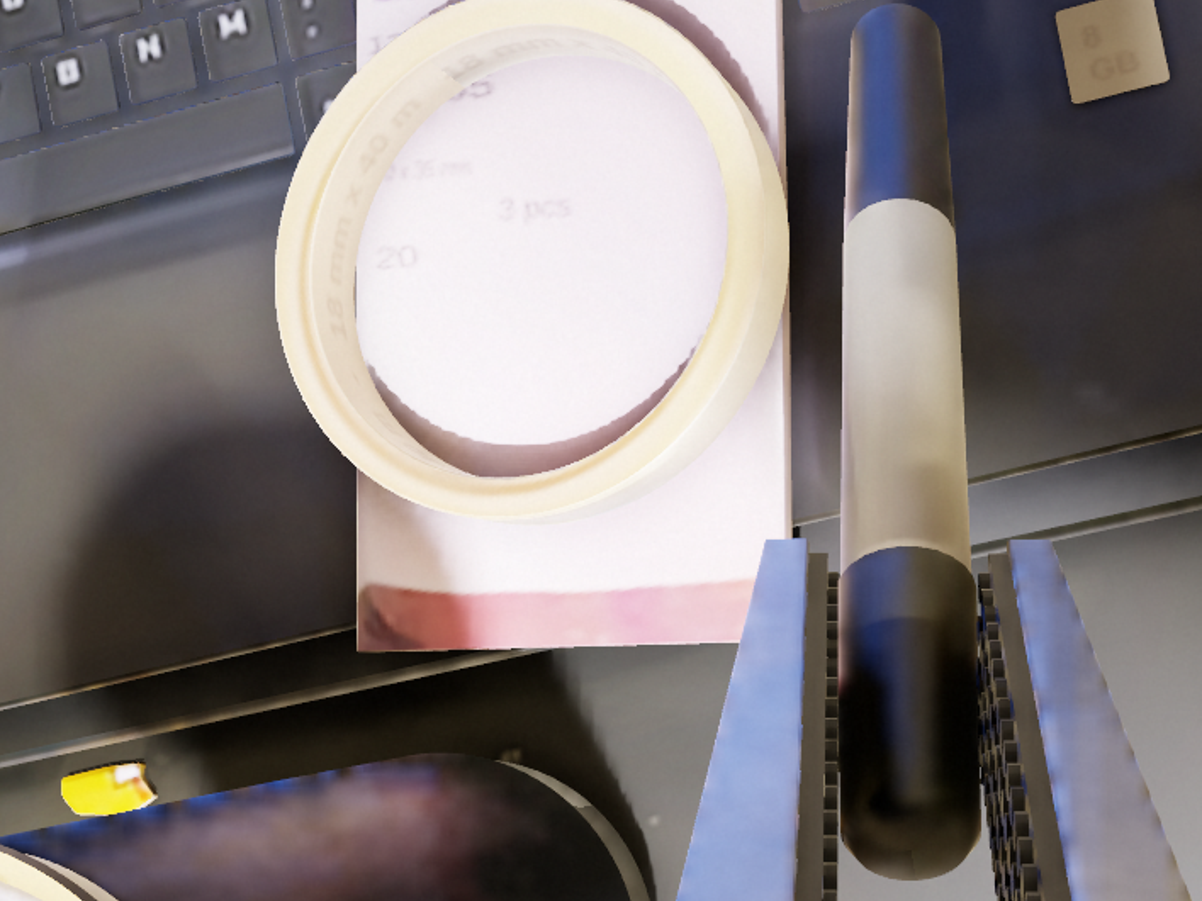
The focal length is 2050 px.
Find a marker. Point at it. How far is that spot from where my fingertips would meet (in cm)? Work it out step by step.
Where the fingertips would meet: at (907, 647), depth: about 21.0 cm
Marker: at (904, 117), depth: about 26.9 cm
Forward = object depth - fingertip depth = 26.9 - 21.0 = 5.9 cm
Right of the fingertips: about 0.1 cm
Down from the fingertips: about -6.7 cm
Distance = sqrt(forward^2 + right^2 + down^2) = sqrt(5.9^2 + 0.1^2 + (-6.7)^2) = 8.9 cm
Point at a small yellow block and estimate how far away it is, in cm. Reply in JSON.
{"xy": [129, 784], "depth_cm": 44.0}
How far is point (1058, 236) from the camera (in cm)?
37.8
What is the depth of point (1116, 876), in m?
0.15
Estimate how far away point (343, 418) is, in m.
0.38
